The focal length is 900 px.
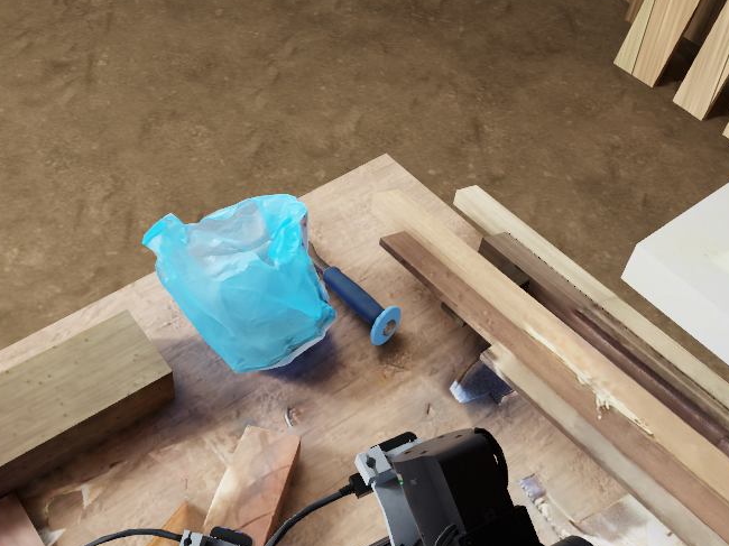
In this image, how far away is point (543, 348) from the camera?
3.663ft

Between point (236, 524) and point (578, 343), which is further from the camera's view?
point (578, 343)

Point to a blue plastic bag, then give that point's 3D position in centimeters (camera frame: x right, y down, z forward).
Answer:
(255,293), at (-12.7, 2.4, 105.1)

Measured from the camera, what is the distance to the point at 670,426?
1.038m

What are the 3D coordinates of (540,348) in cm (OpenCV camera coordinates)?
(21.6, 9.2, 111.5)

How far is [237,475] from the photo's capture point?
1.002m

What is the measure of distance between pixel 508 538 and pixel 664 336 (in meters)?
0.701

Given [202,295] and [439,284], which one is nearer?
[202,295]

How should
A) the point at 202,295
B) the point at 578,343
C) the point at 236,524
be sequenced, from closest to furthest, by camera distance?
1. the point at 236,524
2. the point at 202,295
3. the point at 578,343

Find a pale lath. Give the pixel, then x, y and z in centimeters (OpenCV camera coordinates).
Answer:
[479, 213], at (16.5, -8.5, 130.1)

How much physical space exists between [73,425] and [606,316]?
675mm

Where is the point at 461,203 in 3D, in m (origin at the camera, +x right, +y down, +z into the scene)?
(0.141, -0.101, 1.322)

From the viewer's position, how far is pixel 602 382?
3.508 feet

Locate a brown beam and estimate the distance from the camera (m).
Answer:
(702,525), 0.985 m

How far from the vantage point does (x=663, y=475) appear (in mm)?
1015

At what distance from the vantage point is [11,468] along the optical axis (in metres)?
0.976

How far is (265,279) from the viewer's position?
104.1 cm

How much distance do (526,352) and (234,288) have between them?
1.193ft

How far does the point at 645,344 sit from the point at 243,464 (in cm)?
53.1

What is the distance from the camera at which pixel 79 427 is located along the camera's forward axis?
1009 mm
